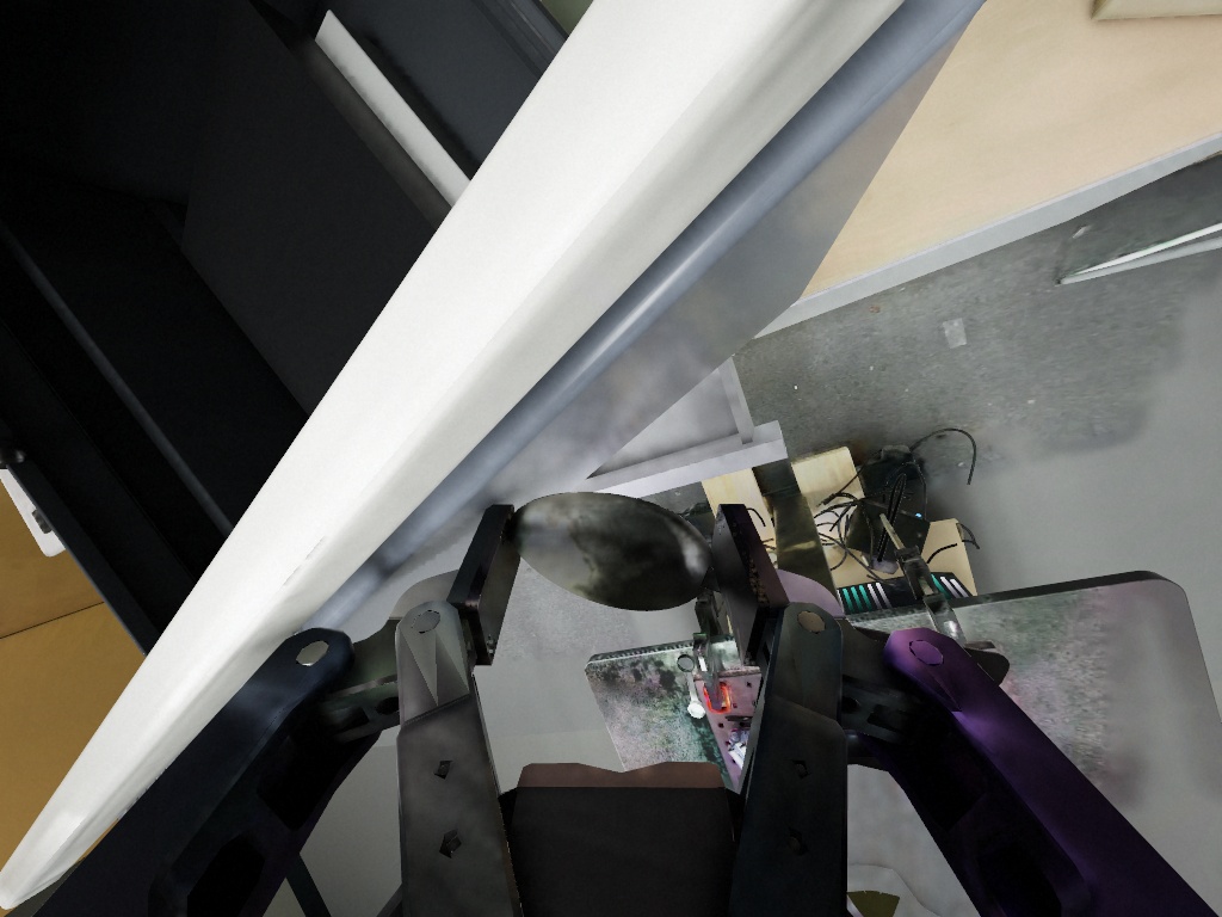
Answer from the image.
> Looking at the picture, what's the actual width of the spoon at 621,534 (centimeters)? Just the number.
3.4
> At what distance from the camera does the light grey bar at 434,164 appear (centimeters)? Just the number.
29.4
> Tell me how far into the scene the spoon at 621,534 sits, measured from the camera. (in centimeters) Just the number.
12.9
